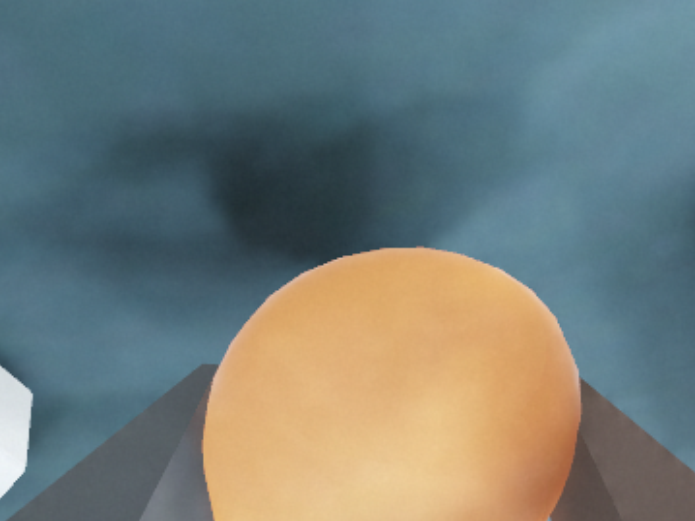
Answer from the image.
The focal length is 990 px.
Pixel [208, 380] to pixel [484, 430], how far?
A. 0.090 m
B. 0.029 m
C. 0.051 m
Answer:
B. 0.029 m
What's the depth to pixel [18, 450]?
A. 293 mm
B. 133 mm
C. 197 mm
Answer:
B. 133 mm
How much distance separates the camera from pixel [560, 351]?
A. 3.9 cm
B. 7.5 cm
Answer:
B. 7.5 cm
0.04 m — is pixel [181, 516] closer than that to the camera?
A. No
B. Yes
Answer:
A. No
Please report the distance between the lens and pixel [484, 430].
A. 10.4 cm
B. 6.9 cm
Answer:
B. 6.9 cm
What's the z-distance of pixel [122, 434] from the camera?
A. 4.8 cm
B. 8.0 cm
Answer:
B. 8.0 cm
